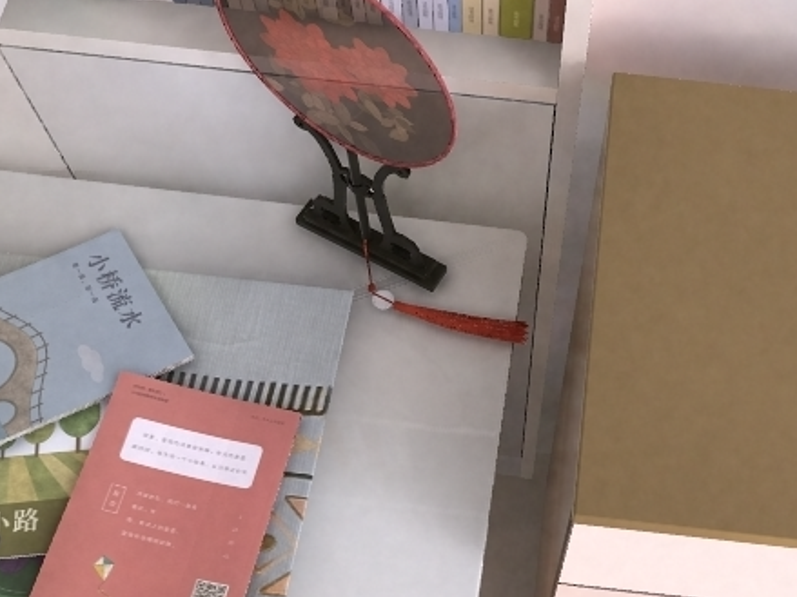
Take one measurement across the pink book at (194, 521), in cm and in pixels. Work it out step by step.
True span: about 16.6 cm
Edge pixels: (76, 484), (261, 542)
Apparent span = sqrt((261 - 76)^2 + (542 - 484)^2) = 194 px
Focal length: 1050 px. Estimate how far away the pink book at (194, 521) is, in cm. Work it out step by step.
Distance from the camera = focal length * true span / apparent span = 1050 * 16.6 / 194 = 89.8 cm
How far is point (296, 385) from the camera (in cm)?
97.1
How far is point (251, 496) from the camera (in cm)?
92.0
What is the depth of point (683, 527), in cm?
68.4
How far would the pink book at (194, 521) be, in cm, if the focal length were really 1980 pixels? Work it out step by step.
Distance from the camera = focal length * true span / apparent span = 1980 * 16.6 / 194 = 169.4 cm
